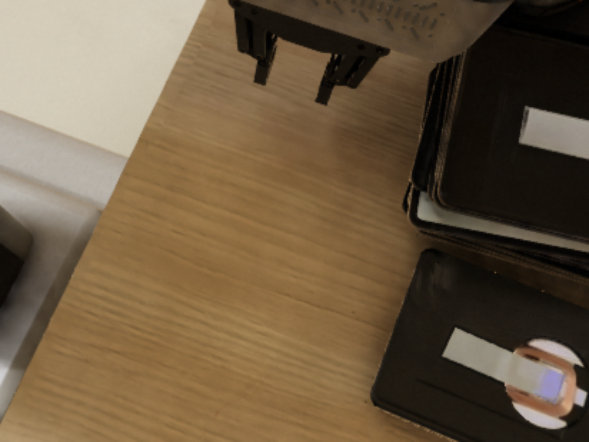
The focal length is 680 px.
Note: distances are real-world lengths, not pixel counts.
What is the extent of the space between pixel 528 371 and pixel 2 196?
2.373ft

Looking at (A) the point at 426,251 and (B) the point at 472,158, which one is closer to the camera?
(B) the point at 472,158

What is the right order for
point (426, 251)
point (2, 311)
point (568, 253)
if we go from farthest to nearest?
point (2, 311), point (426, 251), point (568, 253)

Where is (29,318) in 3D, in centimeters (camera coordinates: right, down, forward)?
(-32.9, 12.0, 84.3)

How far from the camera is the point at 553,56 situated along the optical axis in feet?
1.191

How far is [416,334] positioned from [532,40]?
17.9 cm

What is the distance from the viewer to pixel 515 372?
40.7 centimetres

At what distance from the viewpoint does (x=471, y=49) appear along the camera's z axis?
36.3cm

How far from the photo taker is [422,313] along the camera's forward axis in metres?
0.417

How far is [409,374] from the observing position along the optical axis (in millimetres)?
406

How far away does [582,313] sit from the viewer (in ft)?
1.378

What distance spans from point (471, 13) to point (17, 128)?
0.895 metres

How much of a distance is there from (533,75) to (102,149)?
740 mm

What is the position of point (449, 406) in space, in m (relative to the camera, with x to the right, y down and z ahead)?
(0.090, 0.108, 0.401)

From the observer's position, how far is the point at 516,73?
36.0 centimetres

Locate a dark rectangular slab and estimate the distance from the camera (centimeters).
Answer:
(422, 182), 37.2 centimeters

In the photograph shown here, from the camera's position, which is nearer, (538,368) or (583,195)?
(583,195)

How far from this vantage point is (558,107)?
355mm
